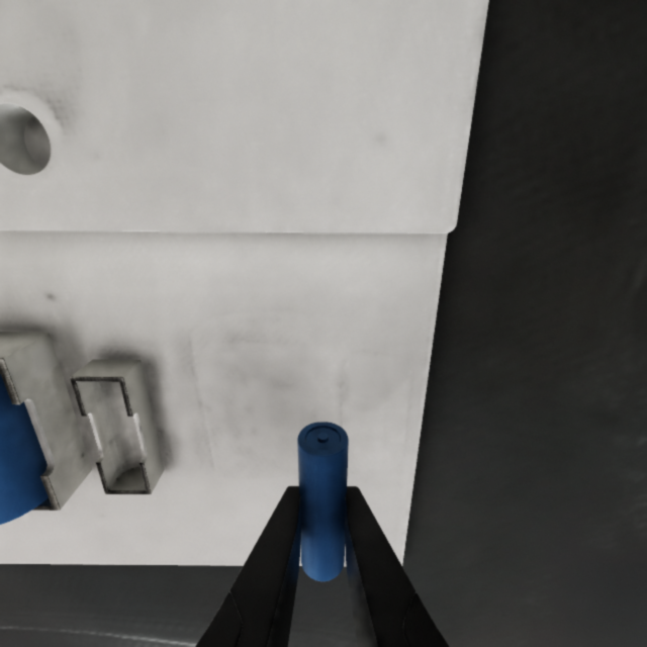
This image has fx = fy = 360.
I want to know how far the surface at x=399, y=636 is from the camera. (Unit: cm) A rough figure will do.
The depth is 7 cm.
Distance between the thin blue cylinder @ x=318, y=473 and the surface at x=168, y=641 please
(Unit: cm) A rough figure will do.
I get 22 cm.
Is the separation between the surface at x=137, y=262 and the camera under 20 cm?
yes
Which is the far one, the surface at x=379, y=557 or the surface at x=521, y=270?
The surface at x=521, y=270 sits farther back.
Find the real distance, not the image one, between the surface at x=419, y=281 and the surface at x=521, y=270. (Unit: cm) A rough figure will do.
My estimate is 4 cm.
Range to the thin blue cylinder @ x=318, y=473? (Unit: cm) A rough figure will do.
9 cm or so.
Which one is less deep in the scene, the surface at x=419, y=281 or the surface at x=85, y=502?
The surface at x=419, y=281 sits closer.
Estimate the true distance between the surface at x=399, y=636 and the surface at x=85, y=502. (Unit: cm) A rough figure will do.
Straight line: 16 cm.
